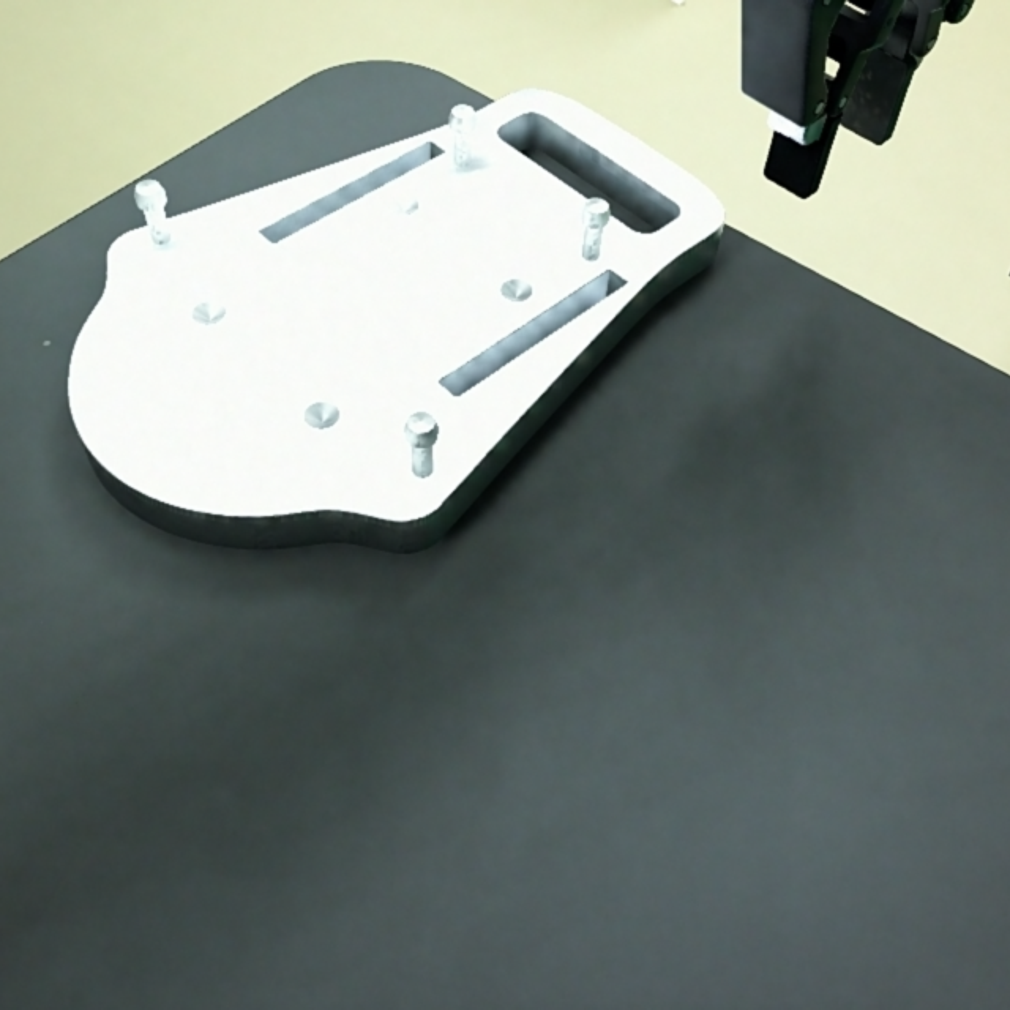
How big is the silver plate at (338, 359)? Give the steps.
Real span ≈ 26.8 cm
Edge pixels: (71, 416), (711, 262)
Apparent span = √((711 − 71)² + (416 − 262)²) = 658 px
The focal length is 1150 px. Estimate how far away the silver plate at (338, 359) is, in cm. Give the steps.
Depth = focal length × real span ÷ apparent span = 1150 × 26.8 ÷ 658 = 46.8 cm
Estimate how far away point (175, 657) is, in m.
0.382
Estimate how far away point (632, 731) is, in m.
0.376
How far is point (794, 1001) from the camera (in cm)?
32.9
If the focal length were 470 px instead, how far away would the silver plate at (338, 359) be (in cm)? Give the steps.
Depth = focal length × real span ÷ apparent span = 470 × 26.8 ÷ 658 = 19.1 cm
